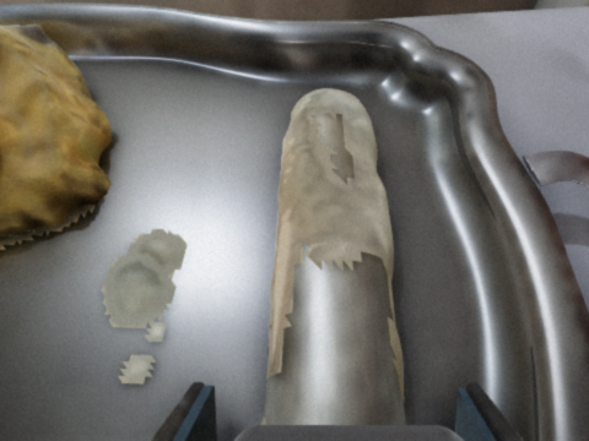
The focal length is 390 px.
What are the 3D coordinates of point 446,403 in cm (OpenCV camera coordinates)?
(5.3, 6.4, 13.1)

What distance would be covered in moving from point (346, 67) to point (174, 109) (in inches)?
4.06

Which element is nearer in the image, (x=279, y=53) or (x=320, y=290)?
(x=320, y=290)

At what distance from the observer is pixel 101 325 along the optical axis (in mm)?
157

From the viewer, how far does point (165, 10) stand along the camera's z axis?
0.24m

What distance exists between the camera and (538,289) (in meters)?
0.13

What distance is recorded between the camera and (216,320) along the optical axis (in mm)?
154

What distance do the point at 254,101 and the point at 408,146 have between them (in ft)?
0.30

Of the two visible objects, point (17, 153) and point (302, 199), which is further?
point (17, 153)

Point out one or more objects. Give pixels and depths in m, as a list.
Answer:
- silver metal utensil (345, 265): 0.135 m

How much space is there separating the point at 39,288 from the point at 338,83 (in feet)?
0.59

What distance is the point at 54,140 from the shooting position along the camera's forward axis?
0.18 m

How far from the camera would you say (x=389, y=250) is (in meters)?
0.15

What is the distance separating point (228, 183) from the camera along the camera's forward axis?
0.633 feet

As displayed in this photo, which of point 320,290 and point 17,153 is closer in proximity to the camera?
point 320,290

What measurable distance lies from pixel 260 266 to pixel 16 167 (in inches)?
4.27

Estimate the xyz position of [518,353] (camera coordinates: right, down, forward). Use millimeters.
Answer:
(79, 47, 131)

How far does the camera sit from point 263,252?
0.556 feet
